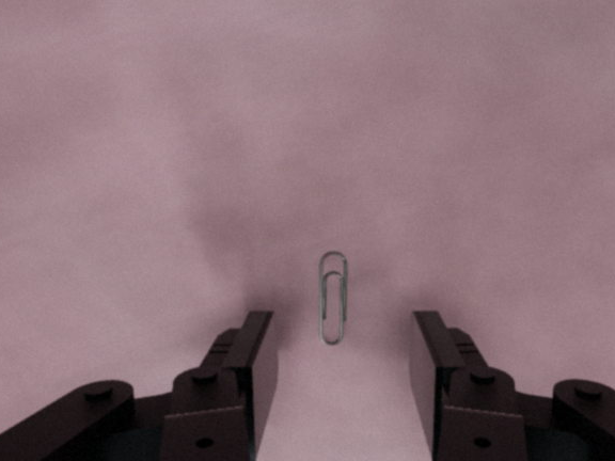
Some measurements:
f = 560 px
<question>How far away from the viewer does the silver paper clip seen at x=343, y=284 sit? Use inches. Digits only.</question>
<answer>6.2</answer>
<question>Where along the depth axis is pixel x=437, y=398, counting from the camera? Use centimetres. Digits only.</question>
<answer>11.7</answer>
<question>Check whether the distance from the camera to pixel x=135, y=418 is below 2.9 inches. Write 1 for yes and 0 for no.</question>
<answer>0</answer>
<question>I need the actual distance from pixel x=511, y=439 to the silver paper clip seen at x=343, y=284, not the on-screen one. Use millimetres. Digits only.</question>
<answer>83</answer>
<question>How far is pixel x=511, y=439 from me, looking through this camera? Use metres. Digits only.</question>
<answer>0.079</answer>
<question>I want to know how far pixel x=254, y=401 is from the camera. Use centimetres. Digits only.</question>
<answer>12.1</answer>
